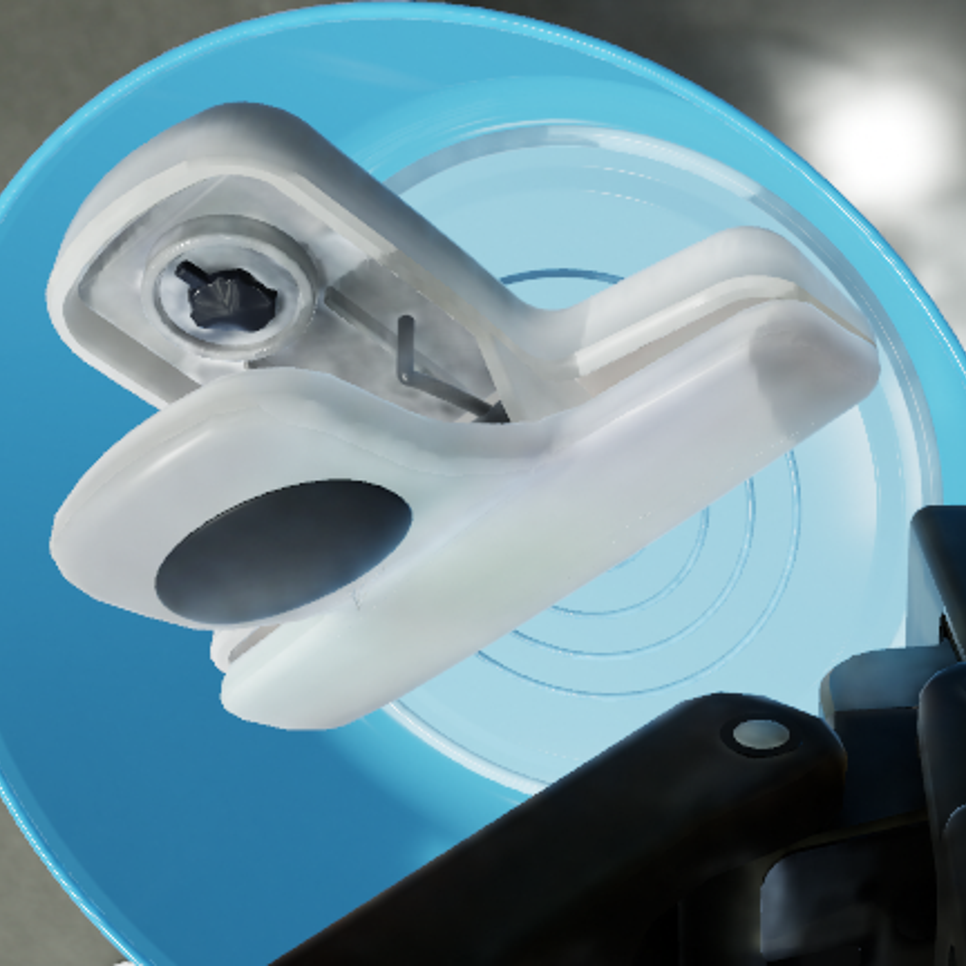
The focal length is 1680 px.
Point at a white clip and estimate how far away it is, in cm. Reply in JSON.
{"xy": [542, 448], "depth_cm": 16.6}
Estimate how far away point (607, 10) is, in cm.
22.8
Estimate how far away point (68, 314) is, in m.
0.164
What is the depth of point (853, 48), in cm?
22.1
